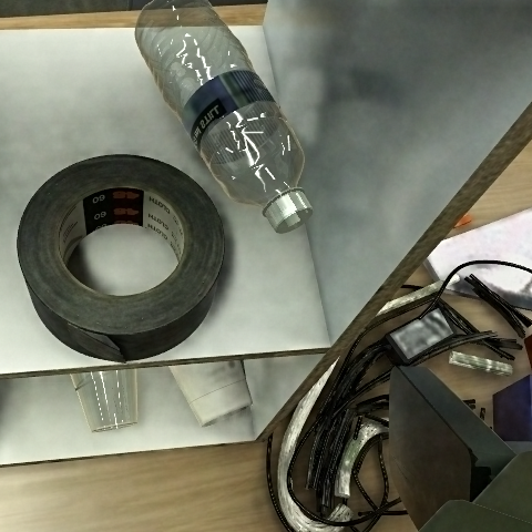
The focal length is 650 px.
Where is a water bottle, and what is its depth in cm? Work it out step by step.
Location: (248, 170)
Edge pixels: (179, 121), (257, 74)
Span in the image = √((257 - 179)² + (121 - 74)²) = 91 px
Actual span ≈ 6.3 cm
Distance from the camera = focal length · actual span / span in the image = 650 · 6.3 / 91 = 45.0 cm
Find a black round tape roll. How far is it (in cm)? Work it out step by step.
Location: (70, 198)
Edge pixels: (92, 157), (157, 354)
Span in the image = √((157 - 92)² + (354 - 157)²) = 207 px
Actual span ≈ 13.4 cm
Distance from the camera = focal length · actual span / span in the image = 650 · 13.4 / 207 = 42.1 cm
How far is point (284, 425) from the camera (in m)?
0.721
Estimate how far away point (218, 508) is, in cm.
67.6
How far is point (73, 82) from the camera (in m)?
0.512
